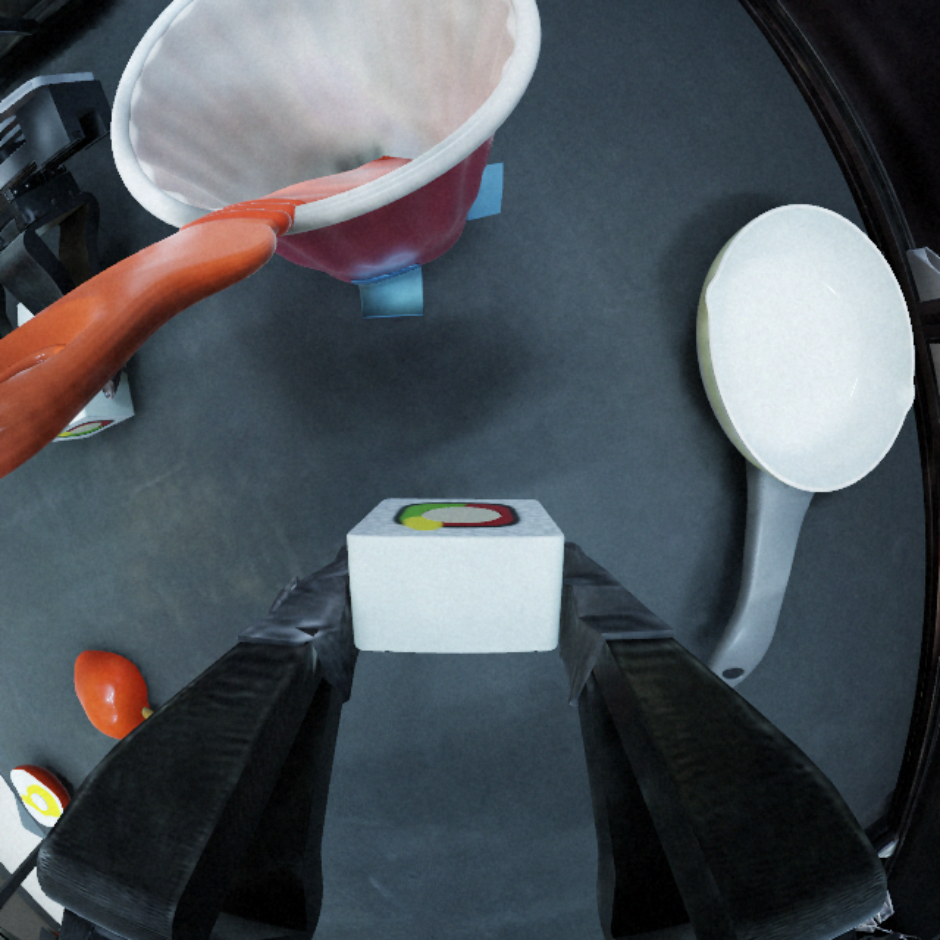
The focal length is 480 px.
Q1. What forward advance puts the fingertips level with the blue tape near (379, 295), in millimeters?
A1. Approx. 119 mm.

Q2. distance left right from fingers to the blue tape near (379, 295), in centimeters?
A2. Best guess: 3.3 cm left.

